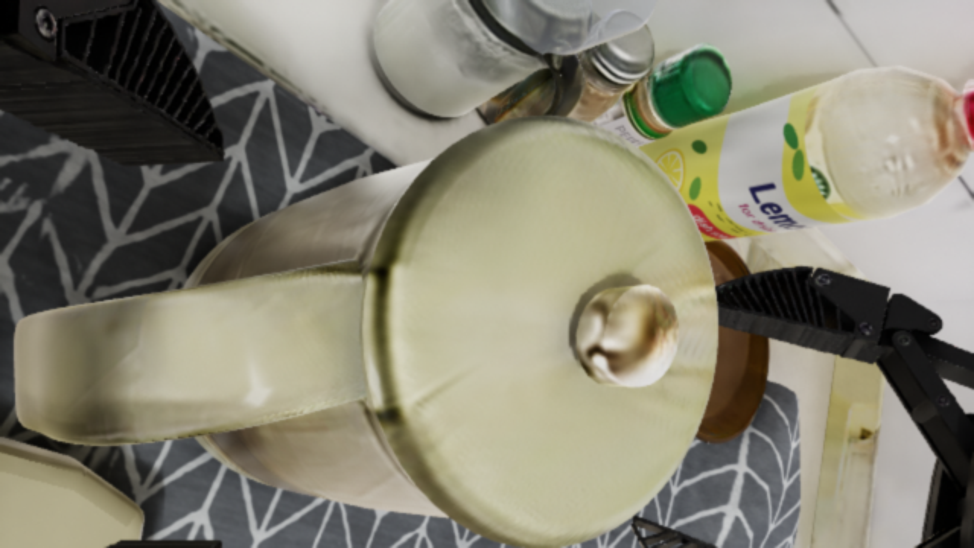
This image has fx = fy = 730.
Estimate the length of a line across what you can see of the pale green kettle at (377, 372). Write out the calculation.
True span ≈ 11.5 cm
Endpoints: (307, 198), (435, 515)
Apparent span = sqrt((435 - 307)^2 + (515 - 198)^2) = 342 px
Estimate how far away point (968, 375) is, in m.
0.282
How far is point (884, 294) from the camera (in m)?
0.292
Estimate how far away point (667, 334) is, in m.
0.202
